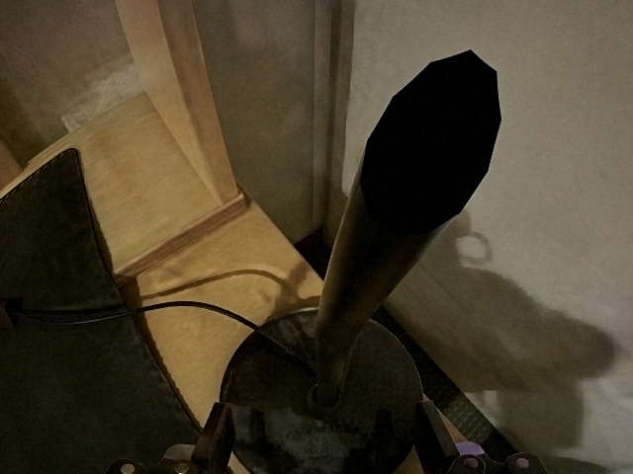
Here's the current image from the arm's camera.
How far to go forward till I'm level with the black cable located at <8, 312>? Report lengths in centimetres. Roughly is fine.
3cm in the pointing direction.
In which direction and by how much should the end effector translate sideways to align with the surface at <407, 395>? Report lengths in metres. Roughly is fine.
It's 0.05m right.
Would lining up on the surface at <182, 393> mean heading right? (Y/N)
N
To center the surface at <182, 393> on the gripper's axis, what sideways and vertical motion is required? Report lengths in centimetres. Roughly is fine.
Shift 9cm left and 3cm down.
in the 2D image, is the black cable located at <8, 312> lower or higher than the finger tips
In the 2D image, the black cable located at <8, 312> appears higher than the finger tips.
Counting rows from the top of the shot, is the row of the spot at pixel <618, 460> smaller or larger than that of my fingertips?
The row number is larger for the spot at pixel <618, 460>.
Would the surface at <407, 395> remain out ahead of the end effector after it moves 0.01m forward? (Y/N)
Y
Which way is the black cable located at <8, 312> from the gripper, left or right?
From what I can see, left.
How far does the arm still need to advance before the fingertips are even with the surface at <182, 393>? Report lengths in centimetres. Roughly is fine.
The surface at <182, 393>: 4cm.
